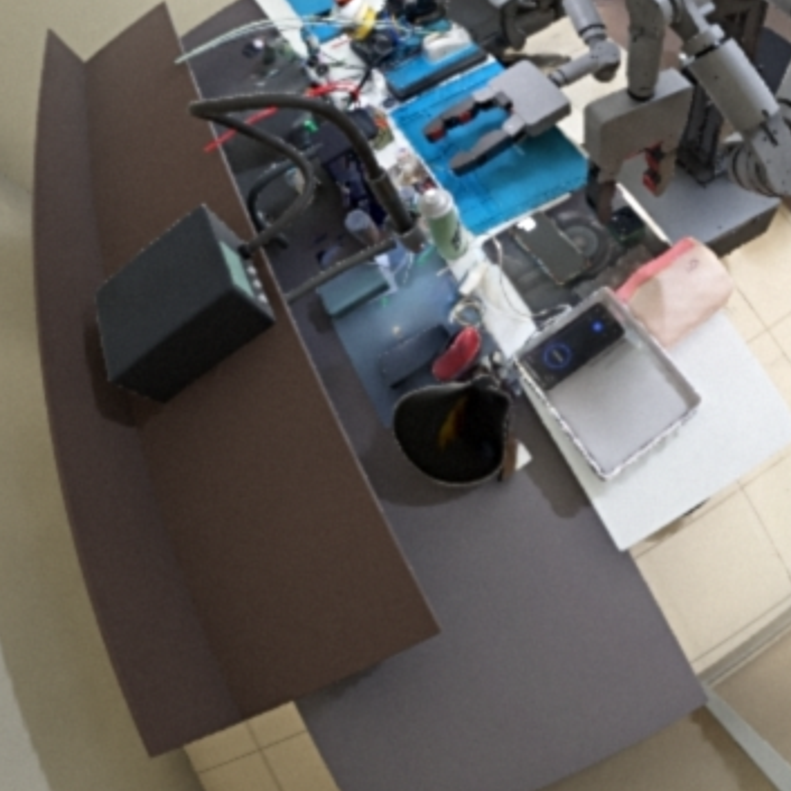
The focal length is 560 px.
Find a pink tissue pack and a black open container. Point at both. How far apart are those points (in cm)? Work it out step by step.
Pink tissue pack: pixel (653, 292), depth ≈ 89.6 cm
Black open container: pixel (444, 449), depth ≈ 94.5 cm
Difference in the image plane ≈ 45.1 cm
Depth difference = 94.5 - 89.6 = 4.9 cm
Straight-line distance = sqrt(difference in the image plane^2 + depth difference^2) = sqrt(45.1^2 + 4.9^2) = 45.4 cm
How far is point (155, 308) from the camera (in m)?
0.705
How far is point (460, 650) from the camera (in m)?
0.948
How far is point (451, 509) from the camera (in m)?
1.004
